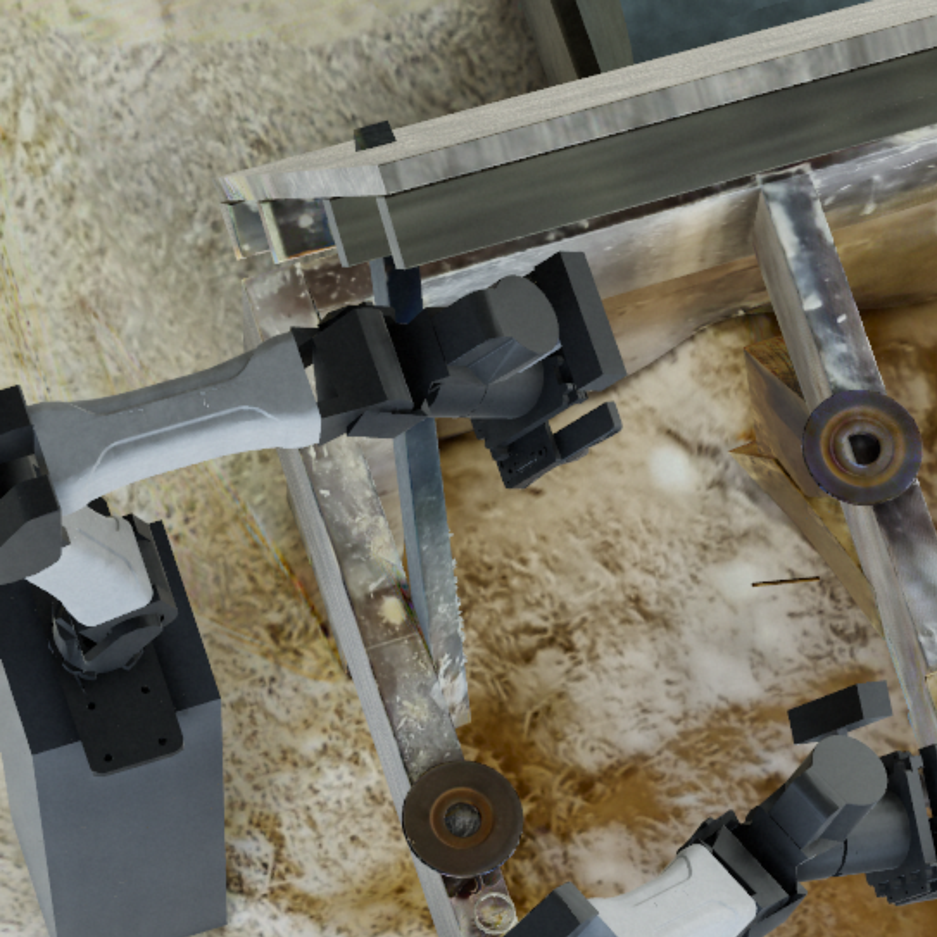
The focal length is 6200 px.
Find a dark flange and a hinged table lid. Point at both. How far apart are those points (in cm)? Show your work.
Dark flange: pixel (421, 822), depth ≈ 440.0 cm
Hinged table lid: pixel (675, 123), depth ≈ 361.0 cm
Gap in the image plane ≈ 44.9 cm
Depth gap = 440.0 − 361.0 = 79.0 cm
Distance = √(gap in the image plane² + depth gap²) = √(44.9² + 79.0²) = 90.9 cm
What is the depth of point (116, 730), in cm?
440.0
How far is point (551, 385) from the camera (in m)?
4.155
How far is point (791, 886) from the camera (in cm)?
424.6
